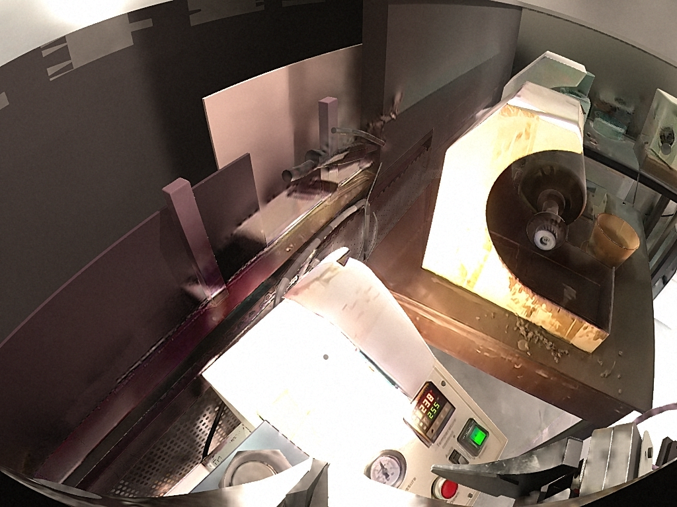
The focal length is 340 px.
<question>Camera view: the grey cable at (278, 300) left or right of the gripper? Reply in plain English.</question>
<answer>Left, I think.</answer>
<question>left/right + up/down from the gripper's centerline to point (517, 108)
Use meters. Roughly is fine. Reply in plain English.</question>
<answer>Shift it 0.22 m right and 0.16 m up.</answer>
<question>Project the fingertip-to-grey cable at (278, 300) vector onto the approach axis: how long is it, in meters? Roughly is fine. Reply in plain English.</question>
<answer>Something like 0.25 m.</answer>
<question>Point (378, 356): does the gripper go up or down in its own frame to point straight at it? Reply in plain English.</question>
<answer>It's down.</answer>
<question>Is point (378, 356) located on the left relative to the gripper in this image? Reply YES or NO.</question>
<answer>NO.</answer>
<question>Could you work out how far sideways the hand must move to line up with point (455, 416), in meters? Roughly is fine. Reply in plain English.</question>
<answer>Roughly 0.13 m right for point (455, 416).</answer>
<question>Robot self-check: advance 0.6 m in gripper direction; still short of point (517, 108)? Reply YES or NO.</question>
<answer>NO.</answer>
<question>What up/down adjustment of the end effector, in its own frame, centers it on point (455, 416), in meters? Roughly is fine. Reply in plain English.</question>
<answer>It's 0.18 m down.</answer>
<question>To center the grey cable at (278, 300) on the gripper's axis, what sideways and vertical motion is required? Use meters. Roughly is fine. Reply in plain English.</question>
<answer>You'd move 0.06 m left and 0.05 m down.</answer>
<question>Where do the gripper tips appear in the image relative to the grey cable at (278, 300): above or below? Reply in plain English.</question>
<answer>In the image, the gripper tips are below the grey cable at (278, 300).</answer>
